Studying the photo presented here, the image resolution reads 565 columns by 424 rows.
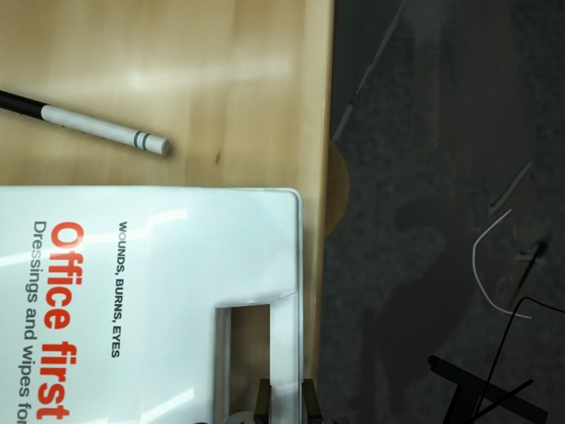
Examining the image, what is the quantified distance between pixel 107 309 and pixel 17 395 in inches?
2.14

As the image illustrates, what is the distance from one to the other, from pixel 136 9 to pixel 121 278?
0.661 feet

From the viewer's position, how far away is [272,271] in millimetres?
147

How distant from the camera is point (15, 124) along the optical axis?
0.664 ft

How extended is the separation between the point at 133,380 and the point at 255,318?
7.8 cm

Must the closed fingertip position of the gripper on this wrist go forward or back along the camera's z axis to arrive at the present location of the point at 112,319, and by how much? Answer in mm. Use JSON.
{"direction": "back", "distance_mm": 24}

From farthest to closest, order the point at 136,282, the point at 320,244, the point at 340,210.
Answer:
the point at 340,210, the point at 320,244, the point at 136,282

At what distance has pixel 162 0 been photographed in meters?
0.212

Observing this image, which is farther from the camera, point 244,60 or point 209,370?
point 244,60

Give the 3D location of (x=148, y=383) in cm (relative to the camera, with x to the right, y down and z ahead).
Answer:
(-6.1, 7.8, 12.8)

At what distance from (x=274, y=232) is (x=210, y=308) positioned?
49 mm

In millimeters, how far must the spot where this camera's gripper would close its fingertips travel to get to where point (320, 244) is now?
91

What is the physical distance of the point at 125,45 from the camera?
0.684 ft

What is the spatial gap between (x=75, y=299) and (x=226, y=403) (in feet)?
0.300

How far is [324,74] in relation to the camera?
8.10 inches

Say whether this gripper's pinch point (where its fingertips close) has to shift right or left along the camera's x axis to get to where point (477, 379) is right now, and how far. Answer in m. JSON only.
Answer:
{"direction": "right", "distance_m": 0.651}

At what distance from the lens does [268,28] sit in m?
0.209

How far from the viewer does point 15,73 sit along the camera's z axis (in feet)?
0.677

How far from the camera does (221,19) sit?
0.210m

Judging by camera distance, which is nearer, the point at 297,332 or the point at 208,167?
the point at 297,332

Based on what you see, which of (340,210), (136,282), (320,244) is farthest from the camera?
(340,210)

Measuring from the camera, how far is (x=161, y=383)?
129 millimetres

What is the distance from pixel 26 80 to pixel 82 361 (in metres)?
0.204

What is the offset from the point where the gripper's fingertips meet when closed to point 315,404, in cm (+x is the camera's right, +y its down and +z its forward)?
(1.3, -1.4, -2.6)

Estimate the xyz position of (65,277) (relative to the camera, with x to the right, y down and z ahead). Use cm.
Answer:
(-10.2, 3.1, 13.3)

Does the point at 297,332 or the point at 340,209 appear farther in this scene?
the point at 340,209

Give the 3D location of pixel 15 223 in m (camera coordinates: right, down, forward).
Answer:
(-0.129, 0.005, 0.136)
